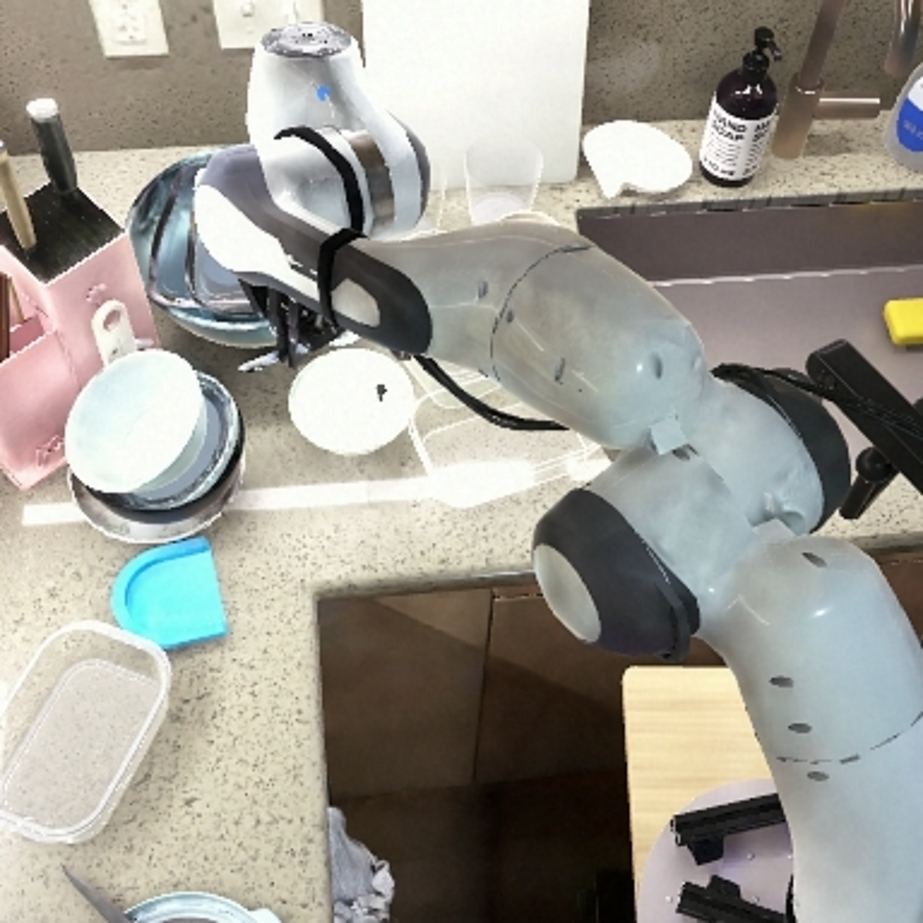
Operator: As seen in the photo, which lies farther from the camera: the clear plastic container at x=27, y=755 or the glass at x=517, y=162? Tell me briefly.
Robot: The glass, it's more distant.
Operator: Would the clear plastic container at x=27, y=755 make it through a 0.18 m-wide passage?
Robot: Yes
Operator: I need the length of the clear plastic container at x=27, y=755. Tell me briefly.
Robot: I'd put the clear plastic container at x=27, y=755 at 0.20 m.
